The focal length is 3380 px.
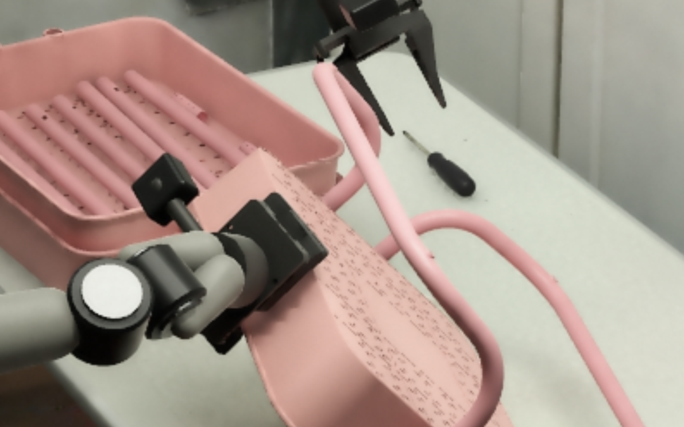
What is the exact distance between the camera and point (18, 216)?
3.188m

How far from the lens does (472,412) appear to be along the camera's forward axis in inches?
100.26

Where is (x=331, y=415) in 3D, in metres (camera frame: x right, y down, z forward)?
(-0.008, 0.152, 2.539)

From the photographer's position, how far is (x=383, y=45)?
300.6 centimetres

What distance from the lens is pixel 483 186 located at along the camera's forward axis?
3.376 meters

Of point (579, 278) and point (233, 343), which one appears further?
point (579, 278)

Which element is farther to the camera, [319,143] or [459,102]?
[459,102]

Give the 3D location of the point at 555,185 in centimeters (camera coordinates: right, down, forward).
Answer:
(21.3, -2.8, 338.0)

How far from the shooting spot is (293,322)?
260.8cm

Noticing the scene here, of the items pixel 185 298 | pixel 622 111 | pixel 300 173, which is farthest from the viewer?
pixel 622 111

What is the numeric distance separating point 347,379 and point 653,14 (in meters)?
1.022

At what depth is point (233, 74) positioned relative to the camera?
3365mm

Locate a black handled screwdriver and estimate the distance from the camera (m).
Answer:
(462, 181), 3.339 m

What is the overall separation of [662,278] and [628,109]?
38.3 cm

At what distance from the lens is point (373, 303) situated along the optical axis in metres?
2.742

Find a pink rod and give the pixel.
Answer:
(102, 138)

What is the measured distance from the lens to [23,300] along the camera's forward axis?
2.449 m

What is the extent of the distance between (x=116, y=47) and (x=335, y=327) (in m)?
0.985

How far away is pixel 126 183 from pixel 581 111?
1.899 feet
